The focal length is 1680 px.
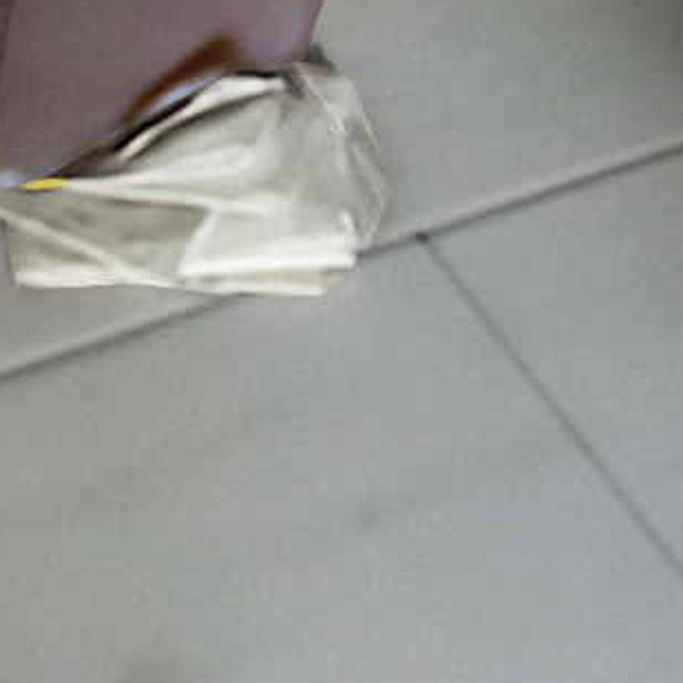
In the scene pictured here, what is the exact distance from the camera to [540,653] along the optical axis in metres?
0.421

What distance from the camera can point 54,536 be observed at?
401 mm

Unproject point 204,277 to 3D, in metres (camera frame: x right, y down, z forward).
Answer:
(-0.038, -0.018, 0.459)

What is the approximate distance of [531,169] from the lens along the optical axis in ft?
1.737

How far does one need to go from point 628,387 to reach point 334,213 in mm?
97

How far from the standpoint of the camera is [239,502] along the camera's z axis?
42.3cm

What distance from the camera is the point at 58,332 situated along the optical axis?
0.439 meters

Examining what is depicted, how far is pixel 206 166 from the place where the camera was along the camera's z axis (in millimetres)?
467

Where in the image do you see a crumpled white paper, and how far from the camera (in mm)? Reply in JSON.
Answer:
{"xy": [127, 211], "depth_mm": 458}

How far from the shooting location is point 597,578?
44.0 cm

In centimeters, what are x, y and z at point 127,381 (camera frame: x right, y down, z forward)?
(-5.6, 1.0, 43.6)

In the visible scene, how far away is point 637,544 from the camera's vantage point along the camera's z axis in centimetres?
45.1
